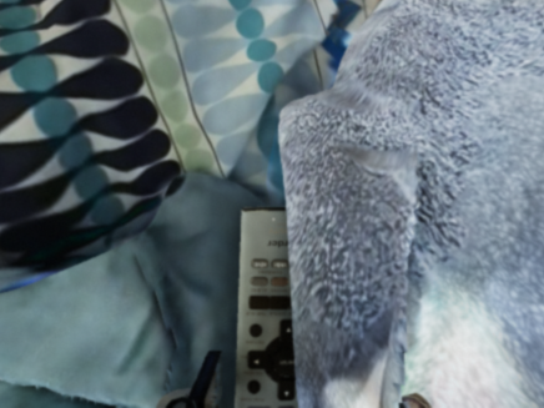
Q1. Compute the distance along the gripper's forward axis from the finger tips to pixel x=235, y=235.
A1. Pixel x=235, y=235 lies ahead of the gripper tips, along the gripper axis, by 1.0 centimeters.

Q2. Tell me the sideways distance I'd have to cover to line up with pixel x=230, y=313.
A2. Measured sideways from the fingers, the position of pixel x=230, y=313 is 3.1 centimeters left.

Q3. Check whether the end effector's approach axis comes within 4 centimeters of pixel x=212, y=222.
A3. no

Q4. How much should the claw move across and up or down to aim at pixel x=235, y=235?
A4. Relative to where the gripper currently aims, pixel x=235, y=235 lies 2.9 centimeters left and 6.6 centimeters up.

Q5. Along the tool's pointing axis, how far past the tip is pixel x=230, y=313?
A5. The gripper's remaining advance to be level with pixel x=230, y=313 is 1.1 centimeters.

